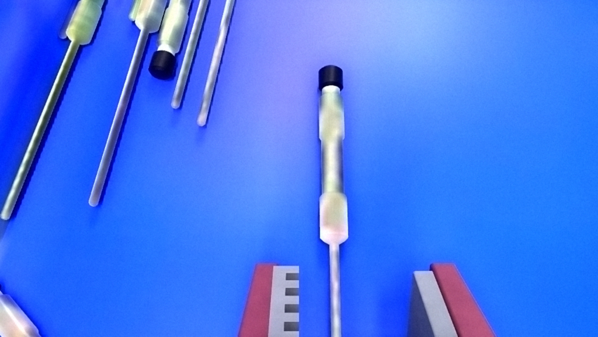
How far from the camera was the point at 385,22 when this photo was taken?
0.489 ft

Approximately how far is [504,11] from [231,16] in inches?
2.77

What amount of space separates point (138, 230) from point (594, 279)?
98mm

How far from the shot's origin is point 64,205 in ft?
0.429

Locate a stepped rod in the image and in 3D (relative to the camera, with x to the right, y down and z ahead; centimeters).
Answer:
(339, 233), at (0.8, 1.4, 12.2)

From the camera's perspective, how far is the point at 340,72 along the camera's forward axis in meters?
0.138

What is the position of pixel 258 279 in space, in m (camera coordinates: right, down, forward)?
(-0.006, 0.017, 0.088)

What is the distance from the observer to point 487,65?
0.472 feet

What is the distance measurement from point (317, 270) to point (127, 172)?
49 mm

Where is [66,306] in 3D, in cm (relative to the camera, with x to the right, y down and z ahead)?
(-4.9, 2.9, 12.2)

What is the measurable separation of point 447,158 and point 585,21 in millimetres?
54

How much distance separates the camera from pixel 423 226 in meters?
0.128

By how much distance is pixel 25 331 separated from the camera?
0.115 metres

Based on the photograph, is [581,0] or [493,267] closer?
[493,267]

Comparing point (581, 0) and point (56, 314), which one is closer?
point (56, 314)

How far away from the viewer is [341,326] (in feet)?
0.394

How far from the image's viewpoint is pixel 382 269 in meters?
0.124
